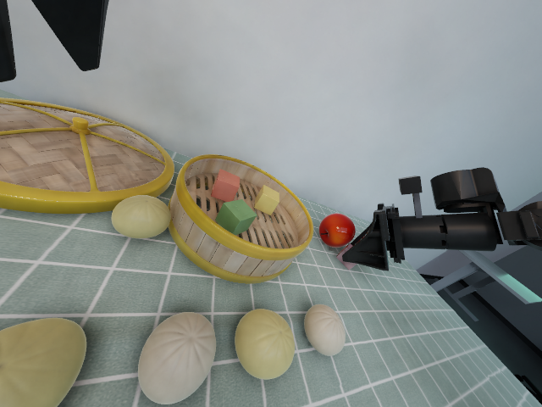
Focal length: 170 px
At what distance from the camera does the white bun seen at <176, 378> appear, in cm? 11
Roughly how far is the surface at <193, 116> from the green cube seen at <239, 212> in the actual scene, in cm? 24
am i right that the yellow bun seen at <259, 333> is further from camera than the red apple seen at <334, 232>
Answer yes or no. no
